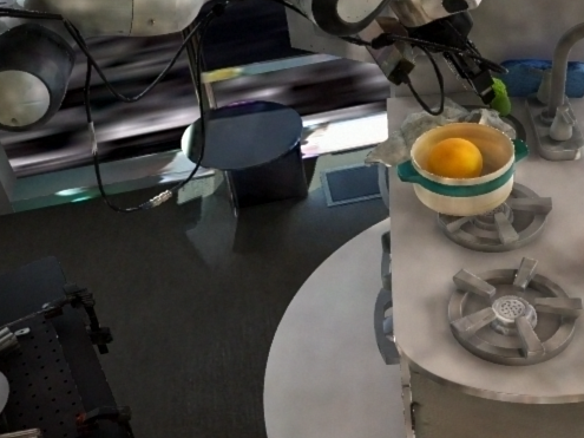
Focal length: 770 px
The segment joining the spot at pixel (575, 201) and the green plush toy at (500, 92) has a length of 21.8 centimeters.
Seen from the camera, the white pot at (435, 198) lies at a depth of 91.1 centimeters.
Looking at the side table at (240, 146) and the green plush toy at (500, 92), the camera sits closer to the green plush toy.
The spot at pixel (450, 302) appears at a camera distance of 83.5 centimeters.
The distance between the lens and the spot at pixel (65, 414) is 118.6 centimeters.
